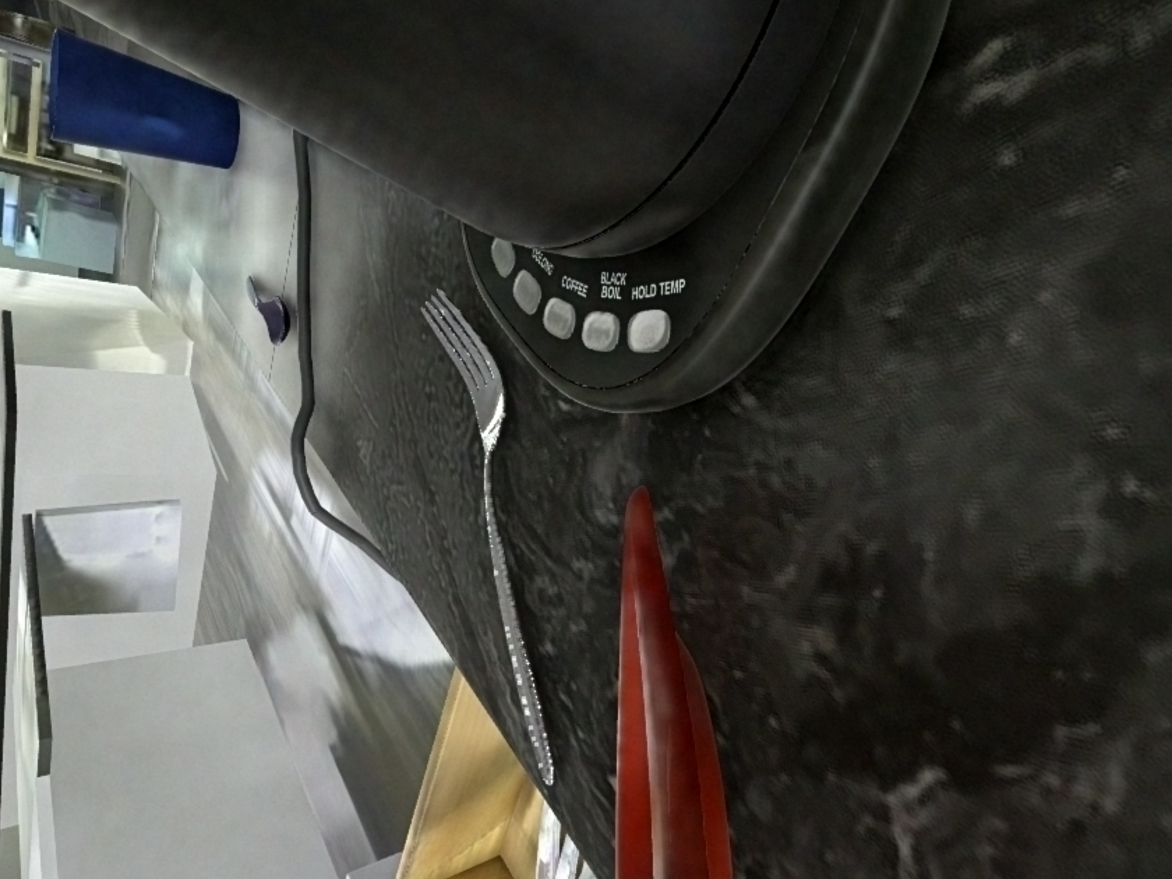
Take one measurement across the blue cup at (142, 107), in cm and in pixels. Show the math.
Physical size ≈ 6.9 cm
Opposite edges: (135, 153), (150, 64)
Apparent size = √((150 − 135)² + (153 − 64)²) = 90 px
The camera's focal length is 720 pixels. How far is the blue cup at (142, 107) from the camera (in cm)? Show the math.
Depth = focal length × physical size ÷ apparent size = 720 × 6.9 ÷ 90 = 55.2 cm
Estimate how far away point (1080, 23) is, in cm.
14.3
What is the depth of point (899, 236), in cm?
17.0
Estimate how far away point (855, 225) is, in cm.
17.9
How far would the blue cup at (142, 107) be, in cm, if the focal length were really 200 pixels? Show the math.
Depth = focal length × physical size ÷ apparent size = 200 × 6.9 ÷ 90 = 15.3 cm
